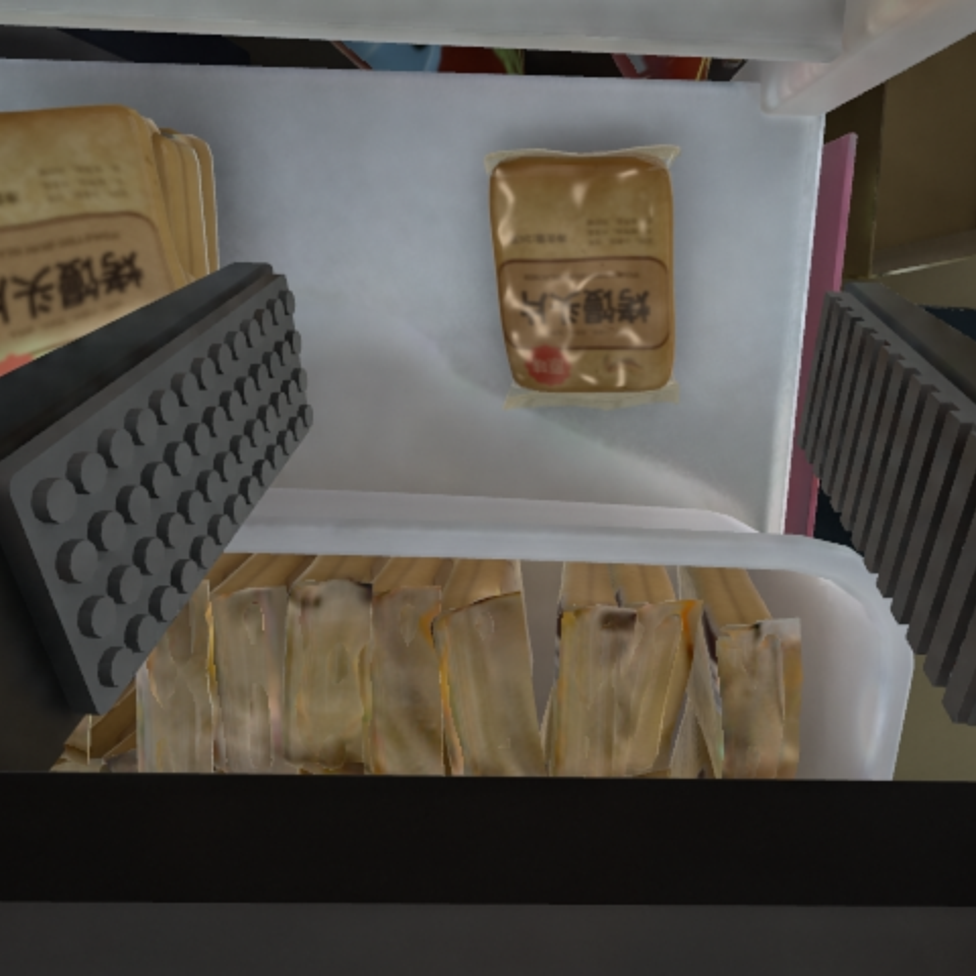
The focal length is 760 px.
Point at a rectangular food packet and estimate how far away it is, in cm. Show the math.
Location: (588, 232)
Endpoints: (582, 152), (590, 408)
Apparent span = √((590 - 582)² + (408 - 152)²) = 256 px
Real span ≈ 7.4 cm
Depth = focal length · real span / apparent span = 760 · 7.4 / 256 = 22.0 cm
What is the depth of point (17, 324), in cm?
18.6
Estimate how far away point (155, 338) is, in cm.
7.0
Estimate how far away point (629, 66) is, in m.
0.385
